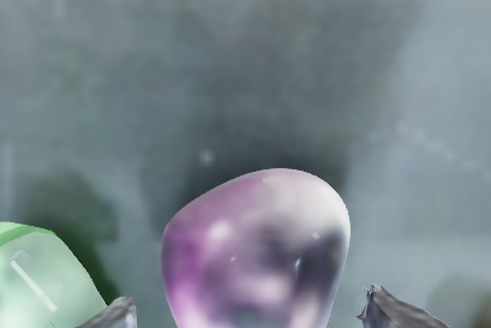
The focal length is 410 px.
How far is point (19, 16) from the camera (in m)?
0.087
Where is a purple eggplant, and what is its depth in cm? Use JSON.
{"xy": [250, 281], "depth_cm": 7.7}
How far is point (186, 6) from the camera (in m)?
0.086
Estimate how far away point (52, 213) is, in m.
0.111
